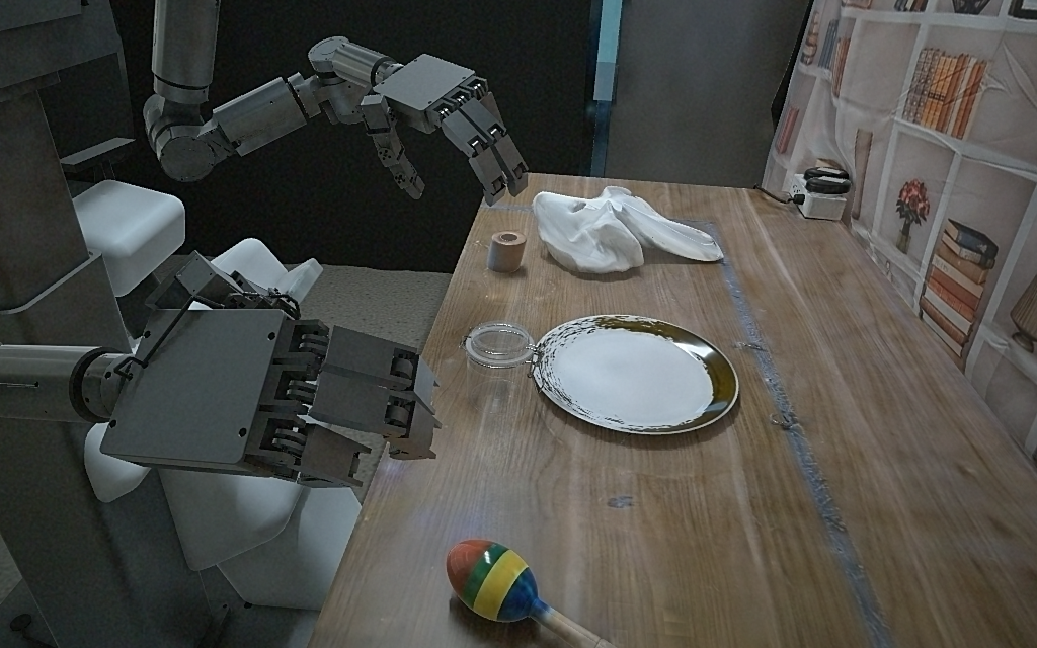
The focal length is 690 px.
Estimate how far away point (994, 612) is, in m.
0.608
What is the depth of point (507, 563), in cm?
56.3
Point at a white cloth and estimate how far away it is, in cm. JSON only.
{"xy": [589, 248], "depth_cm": 112.2}
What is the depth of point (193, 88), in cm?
100.8
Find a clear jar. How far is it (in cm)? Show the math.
Position in the image: (489, 368)
Opposite edges: (496, 320), (512, 413)
Span in pixels = sqrt((512 - 496)^2 + (413 - 320)^2) = 94 px
True span ≈ 11.3 cm
Distance = focal length * true span / span in pixels = 690 * 11.3 / 94 = 82.9 cm
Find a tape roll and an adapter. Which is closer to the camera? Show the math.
Tape roll: pixel (501, 251), depth ≈ 109.5 cm
Adapter: pixel (832, 185), depth ≈ 135.3 cm
Depths: 109.5 < 135.3
Closer: tape roll
